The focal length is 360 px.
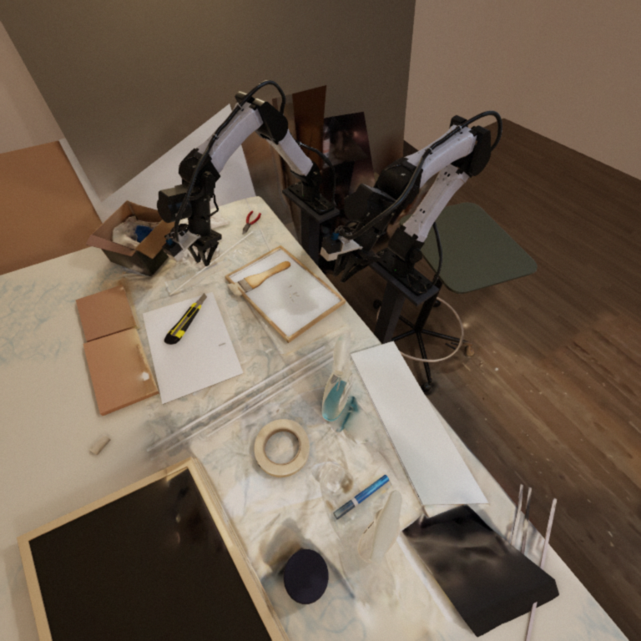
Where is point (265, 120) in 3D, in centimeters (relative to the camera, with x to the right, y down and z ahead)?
(-13.7, -50.0, 89.9)

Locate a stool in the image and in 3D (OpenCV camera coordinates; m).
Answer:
[480,238], at (0.632, -0.325, 1.420)

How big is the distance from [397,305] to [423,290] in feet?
0.478

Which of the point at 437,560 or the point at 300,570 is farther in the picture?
the point at 437,560

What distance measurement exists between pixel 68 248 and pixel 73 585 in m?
1.400

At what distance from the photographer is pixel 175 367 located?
0.898 metres

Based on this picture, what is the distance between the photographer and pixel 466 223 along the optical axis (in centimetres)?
147.4

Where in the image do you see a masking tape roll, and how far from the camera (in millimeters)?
(284, 426), 801 millimeters

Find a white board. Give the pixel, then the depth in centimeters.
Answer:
[410,415], 84.0 centimeters

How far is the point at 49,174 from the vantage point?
56.59 inches

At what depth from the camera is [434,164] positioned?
2.558 feet

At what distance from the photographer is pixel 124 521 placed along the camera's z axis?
65.4 centimetres

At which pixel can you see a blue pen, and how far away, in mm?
(374, 487), 733 mm

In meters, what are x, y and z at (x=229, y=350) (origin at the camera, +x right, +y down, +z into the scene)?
(-0.237, 0.077, 0.933)

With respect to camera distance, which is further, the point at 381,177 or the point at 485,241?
the point at 485,241

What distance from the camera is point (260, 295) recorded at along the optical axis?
3.407ft

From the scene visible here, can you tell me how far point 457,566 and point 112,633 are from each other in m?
0.587

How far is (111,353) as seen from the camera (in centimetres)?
90.5

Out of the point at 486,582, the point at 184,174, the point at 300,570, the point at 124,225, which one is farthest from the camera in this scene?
the point at 124,225

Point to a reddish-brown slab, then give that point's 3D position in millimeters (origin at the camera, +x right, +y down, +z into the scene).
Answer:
[120,382], at (-477, 148, 858)

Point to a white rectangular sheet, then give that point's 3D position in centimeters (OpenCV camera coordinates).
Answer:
(181,375), at (-34.3, 13.5, 88.6)

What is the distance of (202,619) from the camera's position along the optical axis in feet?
1.887

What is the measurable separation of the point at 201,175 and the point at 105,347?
1.621 ft
